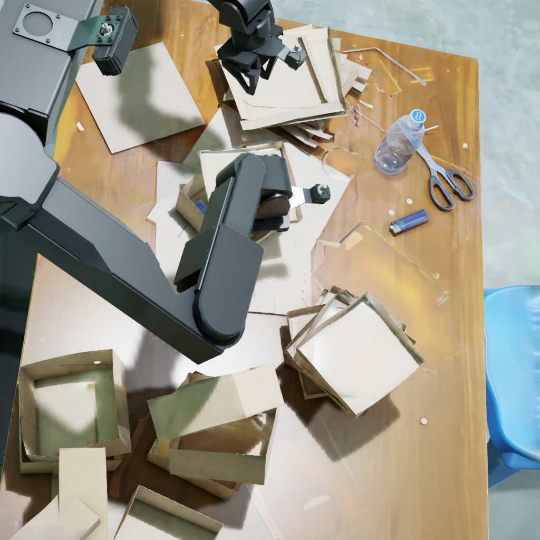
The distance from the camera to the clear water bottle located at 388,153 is 2.19 m.
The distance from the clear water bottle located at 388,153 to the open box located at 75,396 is 0.74 m.
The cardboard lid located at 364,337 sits 1.97 m from the camera.
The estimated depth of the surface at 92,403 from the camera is 1.88 m.
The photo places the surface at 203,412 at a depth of 1.74 m.
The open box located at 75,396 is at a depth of 1.89 m.
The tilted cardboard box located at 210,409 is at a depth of 1.74 m.
